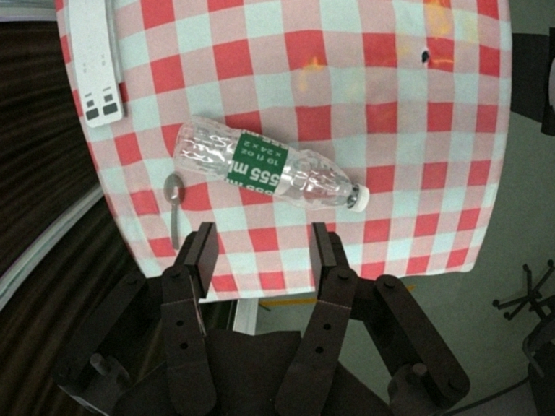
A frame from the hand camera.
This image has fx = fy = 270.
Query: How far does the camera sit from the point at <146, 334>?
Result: 9.9 cm
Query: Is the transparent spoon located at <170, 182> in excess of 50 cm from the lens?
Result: No
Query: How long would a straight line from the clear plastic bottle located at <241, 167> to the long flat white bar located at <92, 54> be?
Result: 23.1 cm
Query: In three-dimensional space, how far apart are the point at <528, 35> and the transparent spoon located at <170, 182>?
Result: 58.8 cm
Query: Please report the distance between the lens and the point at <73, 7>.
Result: 20.0 cm
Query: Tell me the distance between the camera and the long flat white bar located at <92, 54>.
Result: 23.4 cm
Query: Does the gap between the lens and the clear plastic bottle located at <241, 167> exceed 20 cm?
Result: Yes
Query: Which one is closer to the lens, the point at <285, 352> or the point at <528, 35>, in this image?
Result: The point at <285, 352>
